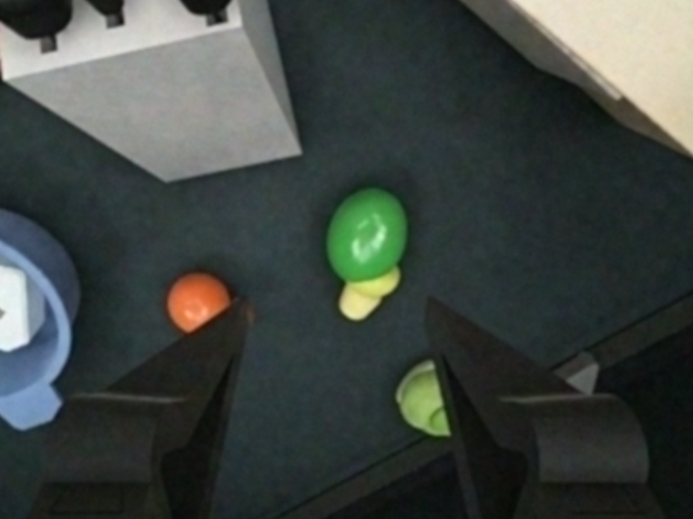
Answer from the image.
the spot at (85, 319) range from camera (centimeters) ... 33.5
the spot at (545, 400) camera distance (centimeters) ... 10.6
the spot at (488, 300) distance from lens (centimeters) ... 34.5
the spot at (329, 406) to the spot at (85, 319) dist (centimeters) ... 16.9
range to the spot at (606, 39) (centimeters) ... 19.6
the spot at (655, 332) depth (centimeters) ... 35.9
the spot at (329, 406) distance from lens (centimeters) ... 37.8
